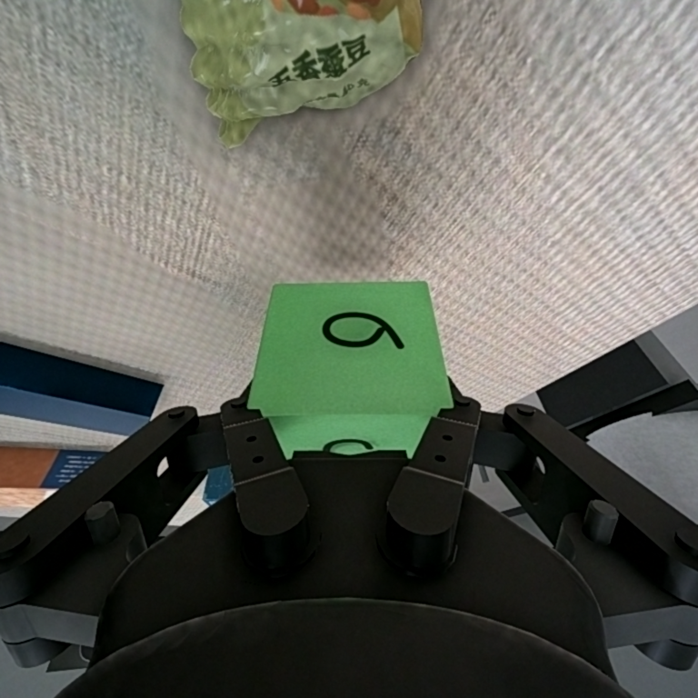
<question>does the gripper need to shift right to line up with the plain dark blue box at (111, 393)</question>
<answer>No.</answer>
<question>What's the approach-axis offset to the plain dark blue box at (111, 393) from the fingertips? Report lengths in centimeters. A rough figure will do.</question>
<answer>Close to 11 centimeters.</answer>
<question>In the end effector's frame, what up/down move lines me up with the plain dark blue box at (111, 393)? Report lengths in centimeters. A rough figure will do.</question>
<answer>The gripper should go 6 centimeters down.</answer>
